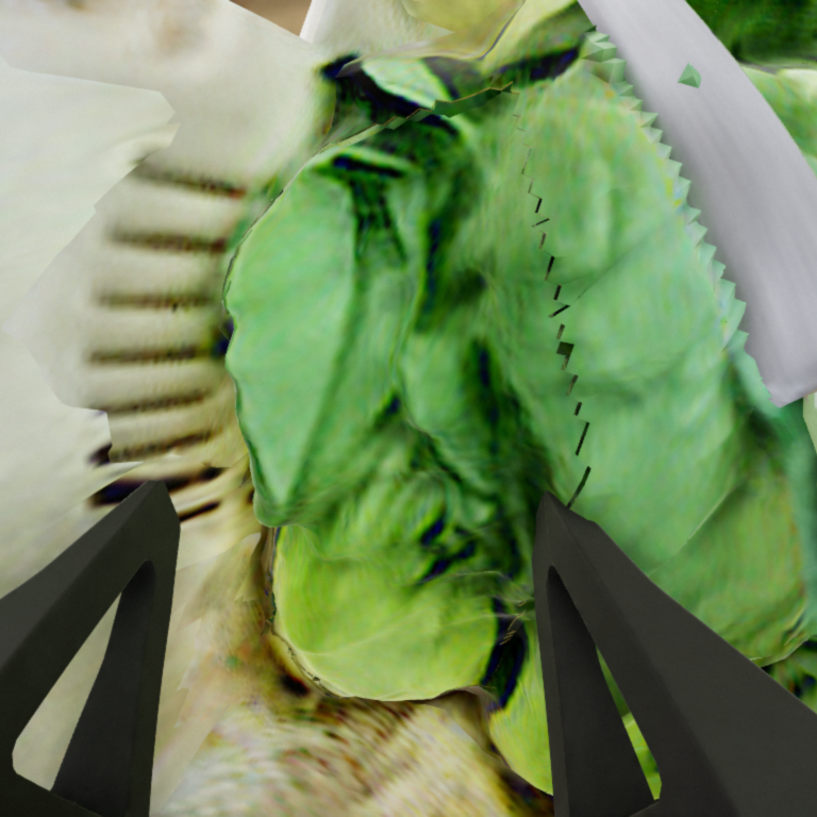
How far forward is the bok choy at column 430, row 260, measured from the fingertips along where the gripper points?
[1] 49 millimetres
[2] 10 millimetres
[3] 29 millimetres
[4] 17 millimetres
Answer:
[3] 29 millimetres
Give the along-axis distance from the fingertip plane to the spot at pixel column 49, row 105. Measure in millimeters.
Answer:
7 millimetres
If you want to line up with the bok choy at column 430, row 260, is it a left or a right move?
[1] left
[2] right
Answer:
[2] right
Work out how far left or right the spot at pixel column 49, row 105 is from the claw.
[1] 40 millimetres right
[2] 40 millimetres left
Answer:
[2] 40 millimetres left
